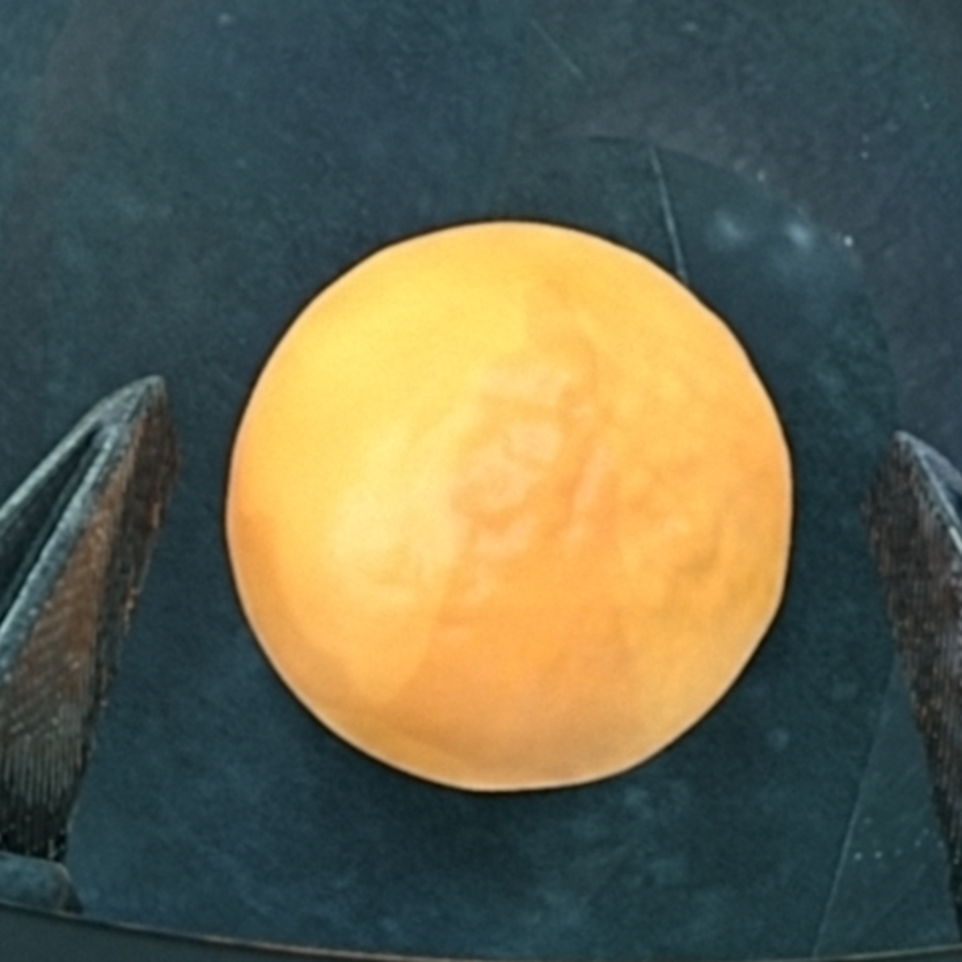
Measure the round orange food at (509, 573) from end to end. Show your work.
True size ≈ 6.2 cm
Opposite edges: (509, 223), (509, 788)
Apparent size = 788 - 223 = 565 px
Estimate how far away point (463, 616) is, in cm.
9.2
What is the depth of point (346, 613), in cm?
9.6
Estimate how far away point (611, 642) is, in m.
0.09
